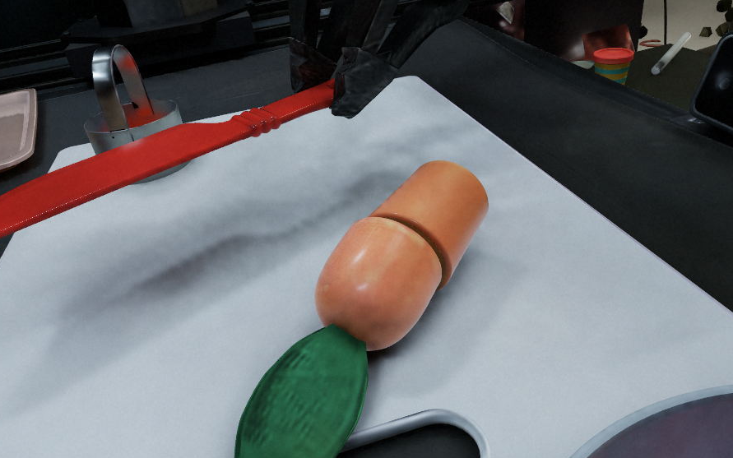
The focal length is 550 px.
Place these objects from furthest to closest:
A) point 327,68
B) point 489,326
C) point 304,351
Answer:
point 327,68 > point 489,326 > point 304,351

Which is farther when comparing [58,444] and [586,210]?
[586,210]

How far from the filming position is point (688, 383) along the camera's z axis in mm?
160

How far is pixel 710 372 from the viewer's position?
163 millimetres

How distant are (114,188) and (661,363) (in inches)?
7.75

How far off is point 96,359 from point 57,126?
339mm

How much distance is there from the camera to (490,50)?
49.2 cm

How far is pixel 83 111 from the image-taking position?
0.49m

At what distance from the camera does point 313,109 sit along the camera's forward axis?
254 mm

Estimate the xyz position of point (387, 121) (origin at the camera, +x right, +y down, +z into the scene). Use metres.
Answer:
(0.014, -0.071, 0.364)

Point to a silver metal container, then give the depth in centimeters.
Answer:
[130, 119], 35.9 centimeters

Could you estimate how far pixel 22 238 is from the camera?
29.0 centimetres

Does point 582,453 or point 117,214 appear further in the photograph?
point 117,214

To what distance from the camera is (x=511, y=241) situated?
231 millimetres

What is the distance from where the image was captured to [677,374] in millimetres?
164

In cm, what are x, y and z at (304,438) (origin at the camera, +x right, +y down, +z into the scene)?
(-1.7, 5.7, 14.8)

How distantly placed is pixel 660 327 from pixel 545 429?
0.06 metres

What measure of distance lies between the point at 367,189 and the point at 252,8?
0.40 m
